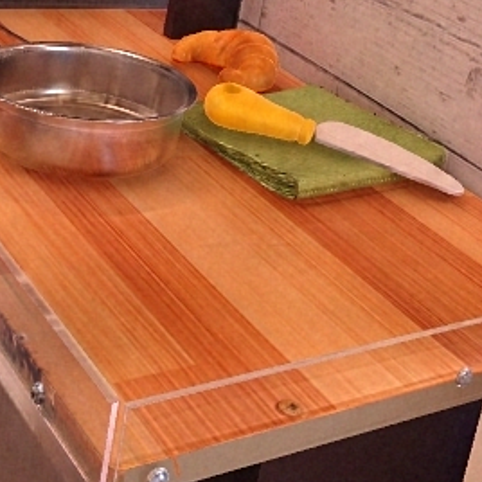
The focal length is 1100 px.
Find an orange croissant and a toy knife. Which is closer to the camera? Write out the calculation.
Orange croissant: at (232, 47), depth: about 61.3 cm
Toy knife: at (225, 105), depth: about 51.7 cm
Depths: 51.7 < 61.3
Closer: toy knife
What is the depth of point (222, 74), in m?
0.597
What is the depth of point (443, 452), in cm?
39.6
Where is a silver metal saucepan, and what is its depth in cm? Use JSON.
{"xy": [139, 108], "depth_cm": 53.5}
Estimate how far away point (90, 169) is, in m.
0.459
